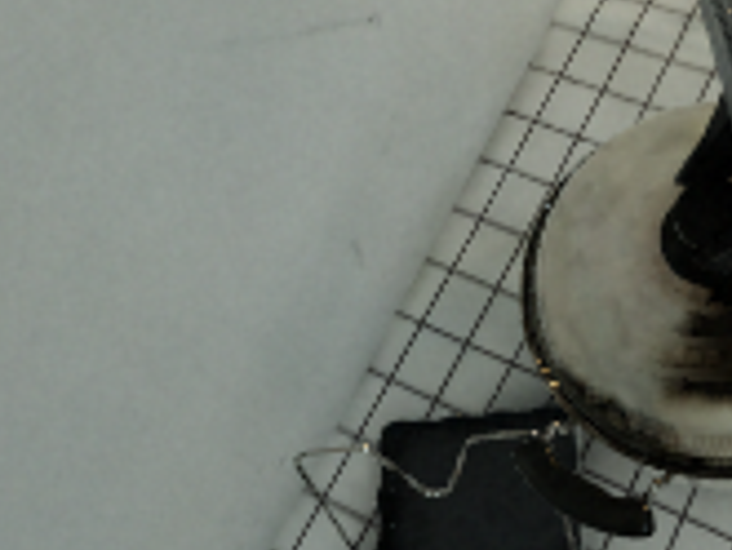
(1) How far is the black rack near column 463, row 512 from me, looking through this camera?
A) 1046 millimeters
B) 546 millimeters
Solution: B
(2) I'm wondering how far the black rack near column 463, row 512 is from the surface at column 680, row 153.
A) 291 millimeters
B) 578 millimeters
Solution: A
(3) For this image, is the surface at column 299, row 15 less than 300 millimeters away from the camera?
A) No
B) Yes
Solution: A
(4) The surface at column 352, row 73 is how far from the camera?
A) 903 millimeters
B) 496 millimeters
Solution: B
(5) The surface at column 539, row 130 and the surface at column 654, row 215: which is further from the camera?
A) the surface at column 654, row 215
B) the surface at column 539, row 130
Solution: B
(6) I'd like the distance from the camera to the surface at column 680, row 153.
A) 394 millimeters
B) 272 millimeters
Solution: A
